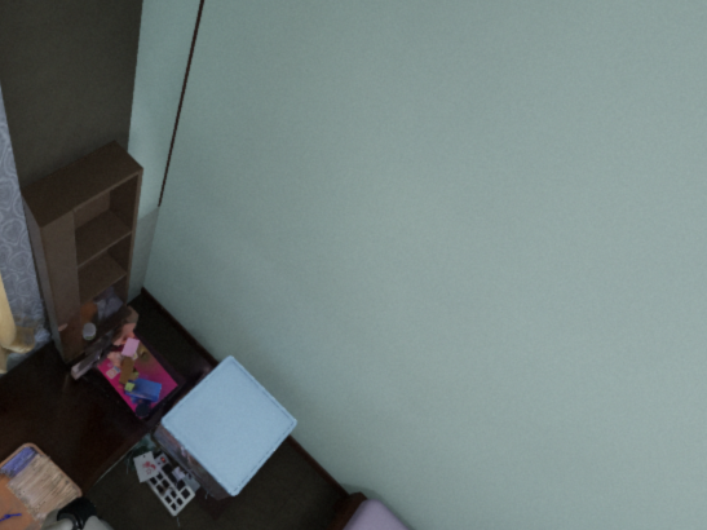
1. Estimate the distance from the camera to the light blue storage box seen at (204, 428).
1.9 m
2. Estimate the real-world distance between point (400, 87) and point (509, 411).
1.0 m
3. the depth at point (436, 491)?
2.0 m
4. Depth reading at point (617, 352)?
1.2 m
5. Estimate the distance from the camera to point (400, 87).
1.1 m
